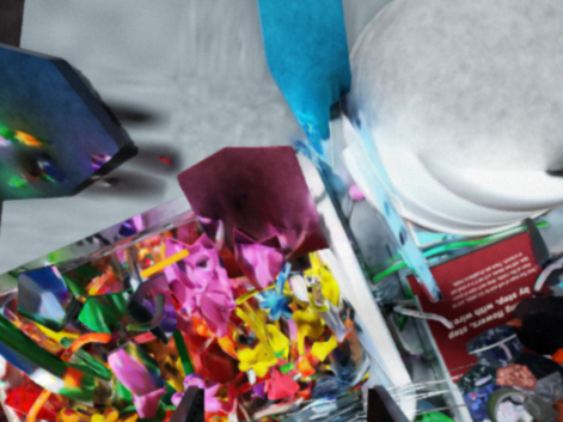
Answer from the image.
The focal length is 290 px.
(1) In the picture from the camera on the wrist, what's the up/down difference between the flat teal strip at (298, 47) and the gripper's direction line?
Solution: That's 28.1 centimeters up, gripper frame.
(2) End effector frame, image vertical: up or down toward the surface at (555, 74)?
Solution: Direction: up.
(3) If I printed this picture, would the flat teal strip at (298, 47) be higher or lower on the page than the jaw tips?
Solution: In the picture, the flat teal strip at (298, 47) appears higher than the jaw tips.
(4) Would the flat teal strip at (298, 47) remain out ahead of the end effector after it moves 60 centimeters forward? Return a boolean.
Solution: false
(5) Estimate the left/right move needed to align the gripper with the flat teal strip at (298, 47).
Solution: 2.8 centimeters right, roughly.
